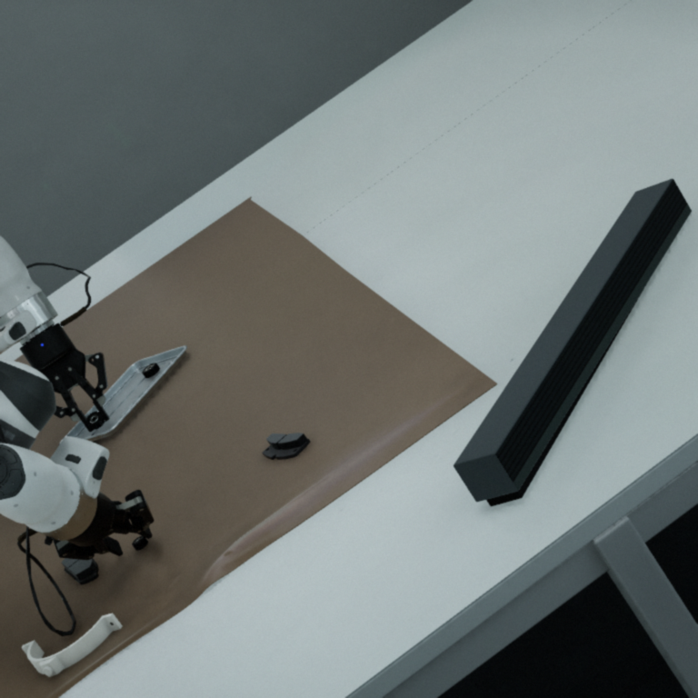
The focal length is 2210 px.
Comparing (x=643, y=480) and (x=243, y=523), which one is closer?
(x=643, y=480)

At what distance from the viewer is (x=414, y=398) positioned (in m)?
2.87

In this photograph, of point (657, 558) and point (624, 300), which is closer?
point (624, 300)

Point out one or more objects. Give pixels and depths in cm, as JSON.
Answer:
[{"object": "dark grey curved block", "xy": [285, 444], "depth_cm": 296.1}]

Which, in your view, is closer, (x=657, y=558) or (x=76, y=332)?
(x=657, y=558)

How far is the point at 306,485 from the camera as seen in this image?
2828mm

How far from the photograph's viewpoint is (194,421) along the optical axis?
330.8cm

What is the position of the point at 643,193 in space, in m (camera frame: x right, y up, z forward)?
(0.381, 0.202, 2.871)

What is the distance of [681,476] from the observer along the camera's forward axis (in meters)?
2.33

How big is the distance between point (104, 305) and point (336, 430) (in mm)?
1366

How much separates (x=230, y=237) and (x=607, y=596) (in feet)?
3.18

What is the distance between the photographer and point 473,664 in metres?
2.31

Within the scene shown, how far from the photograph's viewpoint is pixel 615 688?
3504 millimetres

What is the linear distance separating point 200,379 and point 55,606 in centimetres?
59.8

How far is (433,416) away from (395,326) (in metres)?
0.39

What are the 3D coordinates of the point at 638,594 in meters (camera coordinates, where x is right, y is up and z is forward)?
(0.305, -0.259, 2.333)

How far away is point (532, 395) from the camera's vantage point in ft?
8.17

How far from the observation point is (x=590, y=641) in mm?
3680
